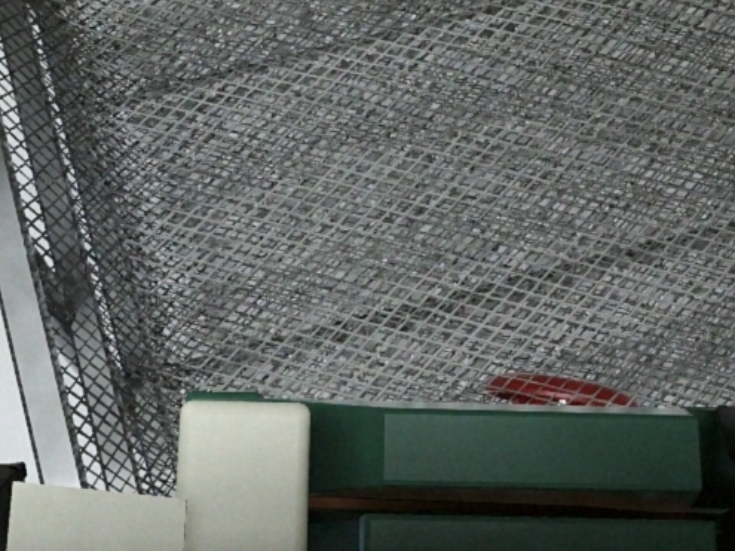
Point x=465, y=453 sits 3.6 inches from the camera.
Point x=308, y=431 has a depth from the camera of 3.6 inches.
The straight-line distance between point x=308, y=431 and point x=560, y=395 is 6.6 inches.
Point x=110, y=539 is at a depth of 3.4 inches.
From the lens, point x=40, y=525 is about 3.4 inches away.
